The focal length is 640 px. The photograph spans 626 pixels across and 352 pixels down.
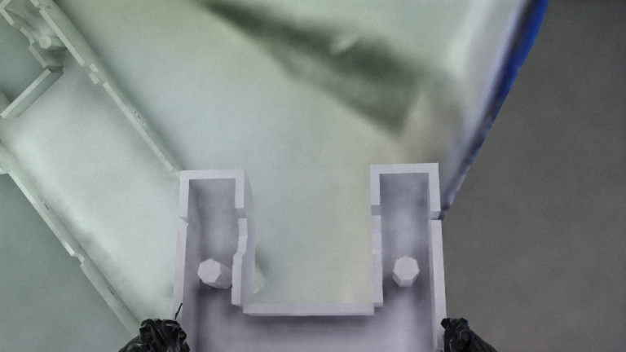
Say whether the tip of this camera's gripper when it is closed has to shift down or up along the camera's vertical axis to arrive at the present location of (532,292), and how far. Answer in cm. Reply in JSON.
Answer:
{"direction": "down", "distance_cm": 5.1}

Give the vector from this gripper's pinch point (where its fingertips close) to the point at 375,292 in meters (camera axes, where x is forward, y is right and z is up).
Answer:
(-0.003, 0.010, 0.010)

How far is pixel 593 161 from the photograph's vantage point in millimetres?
412

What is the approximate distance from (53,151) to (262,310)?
4.48 inches

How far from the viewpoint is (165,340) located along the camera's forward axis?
86mm

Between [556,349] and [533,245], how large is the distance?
0.238 ft

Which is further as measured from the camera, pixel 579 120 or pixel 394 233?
pixel 579 120

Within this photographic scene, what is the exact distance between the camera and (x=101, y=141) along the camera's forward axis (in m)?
0.18

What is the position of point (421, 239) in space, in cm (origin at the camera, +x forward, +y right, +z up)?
(10.5, 1.8, -1.0)

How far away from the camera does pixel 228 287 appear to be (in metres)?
0.11

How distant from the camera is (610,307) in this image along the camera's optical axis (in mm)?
420

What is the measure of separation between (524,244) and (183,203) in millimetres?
364

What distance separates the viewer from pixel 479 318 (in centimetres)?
43.8

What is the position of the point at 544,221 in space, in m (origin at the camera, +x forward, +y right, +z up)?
(0.422, 0.152, -0.030)

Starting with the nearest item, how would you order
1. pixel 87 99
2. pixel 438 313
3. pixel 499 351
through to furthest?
1. pixel 438 313
2. pixel 87 99
3. pixel 499 351

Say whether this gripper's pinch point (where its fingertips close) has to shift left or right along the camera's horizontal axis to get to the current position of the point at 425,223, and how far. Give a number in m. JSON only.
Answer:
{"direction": "right", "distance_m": 0.019}

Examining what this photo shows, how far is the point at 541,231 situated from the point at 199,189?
36.1 centimetres

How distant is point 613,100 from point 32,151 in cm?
35.1

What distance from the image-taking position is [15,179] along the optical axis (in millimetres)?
184

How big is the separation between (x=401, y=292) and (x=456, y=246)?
344 millimetres

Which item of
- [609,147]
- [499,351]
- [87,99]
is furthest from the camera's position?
[499,351]

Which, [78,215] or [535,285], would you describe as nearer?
[78,215]

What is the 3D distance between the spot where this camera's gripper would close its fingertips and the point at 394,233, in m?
0.02

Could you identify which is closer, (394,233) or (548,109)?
(394,233)

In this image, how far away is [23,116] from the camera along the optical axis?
18.6 centimetres

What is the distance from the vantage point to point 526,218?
1.391ft

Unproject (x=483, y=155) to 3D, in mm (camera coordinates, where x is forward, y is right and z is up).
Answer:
(425, 113, 14)
